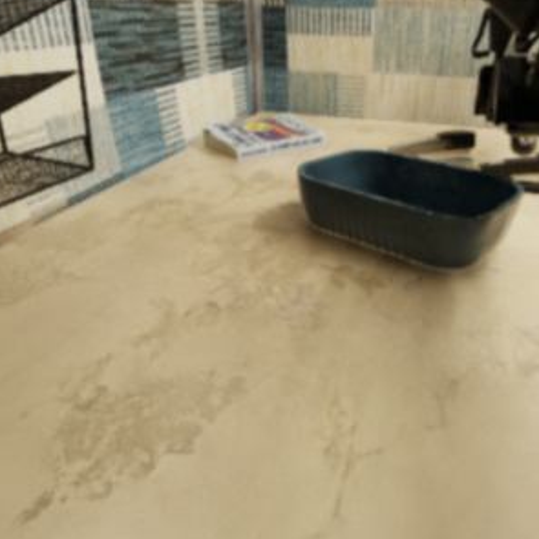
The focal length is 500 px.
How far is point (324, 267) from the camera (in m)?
0.507
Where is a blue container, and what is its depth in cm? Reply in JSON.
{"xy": [435, 216], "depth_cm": 46.5}
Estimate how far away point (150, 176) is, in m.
0.761
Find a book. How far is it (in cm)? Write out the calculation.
Pixel: (245, 134)
Edges: (204, 143), (321, 130)
Apparent size = √((321 − 204)² + (143 − 130)²) = 118 px
True size ≈ 22.0 cm
Distance = focal length × true size / apparent size = 500 × 22.0 / 118 = 93.2 cm
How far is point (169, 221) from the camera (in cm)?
60.5
